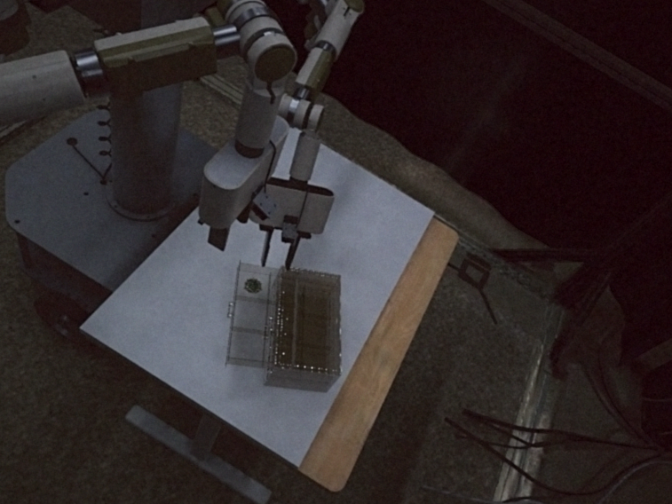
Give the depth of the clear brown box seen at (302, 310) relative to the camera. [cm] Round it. 113 centimetres.
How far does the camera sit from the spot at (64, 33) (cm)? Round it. 232 centimetres.
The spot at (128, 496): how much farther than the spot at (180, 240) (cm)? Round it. 20 centimetres.
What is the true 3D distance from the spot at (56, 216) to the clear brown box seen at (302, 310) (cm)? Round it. 75 centimetres.
